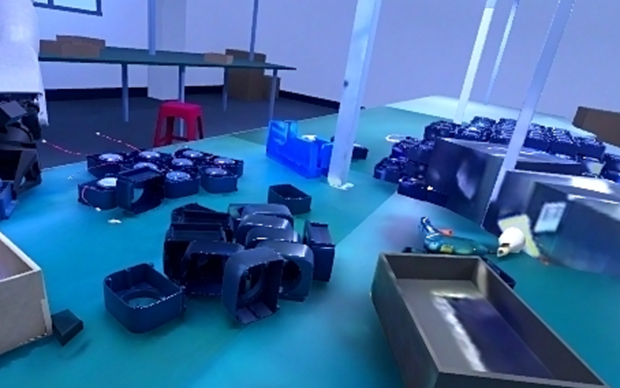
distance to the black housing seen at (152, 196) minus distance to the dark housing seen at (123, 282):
26.8 centimetres.
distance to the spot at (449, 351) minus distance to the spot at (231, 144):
-79.0 centimetres.
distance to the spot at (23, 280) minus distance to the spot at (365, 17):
-47.8 centimetres.
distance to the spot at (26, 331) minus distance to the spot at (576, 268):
-35.3 centimetres.
